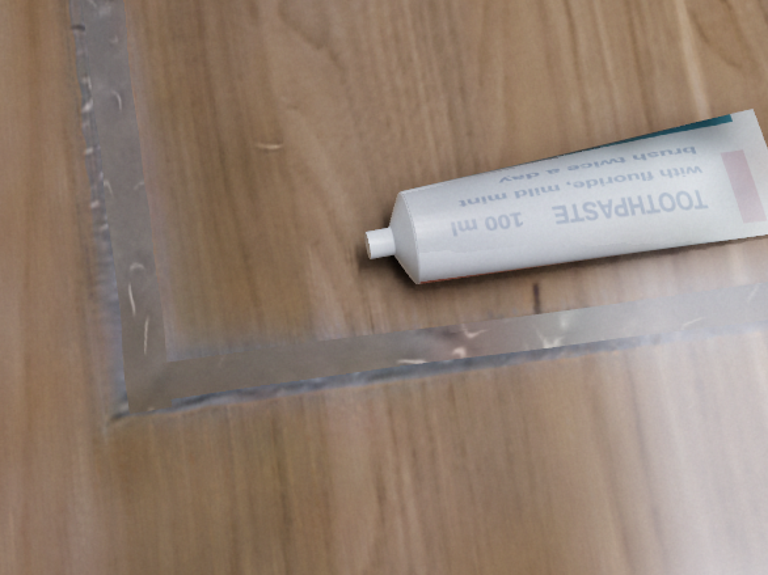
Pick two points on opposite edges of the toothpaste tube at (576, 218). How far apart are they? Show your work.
Real span ≈ 4.5 cm
Edges: (563, 153), (584, 259)
Apparent span = sqrt((584 - 563)^2 + (259 - 153)^2) = 108 px
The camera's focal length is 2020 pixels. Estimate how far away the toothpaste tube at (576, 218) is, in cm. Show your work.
Depth = focal length * real span / apparent span = 2020 * 4.5 / 108 = 84.2 cm
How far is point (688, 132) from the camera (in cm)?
83.6
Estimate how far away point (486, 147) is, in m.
0.840
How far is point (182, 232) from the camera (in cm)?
82.0
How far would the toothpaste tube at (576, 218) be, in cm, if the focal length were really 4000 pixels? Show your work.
Depth = focal length * real span / apparent span = 4000 * 4.5 / 108 = 166.7 cm
